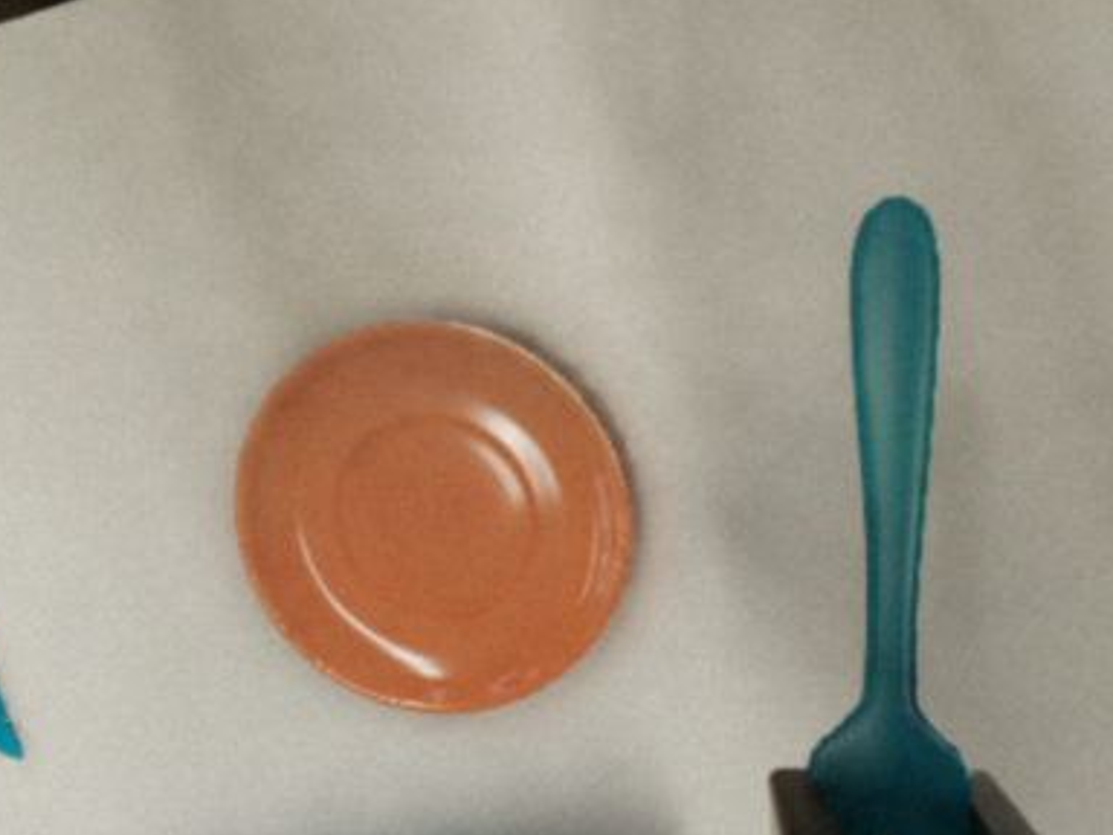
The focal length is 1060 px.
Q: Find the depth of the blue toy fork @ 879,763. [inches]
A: 6 in.
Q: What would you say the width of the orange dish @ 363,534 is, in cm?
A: 10 cm.
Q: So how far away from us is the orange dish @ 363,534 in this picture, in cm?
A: 27 cm.
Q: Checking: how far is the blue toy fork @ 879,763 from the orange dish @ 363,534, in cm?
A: 15 cm.
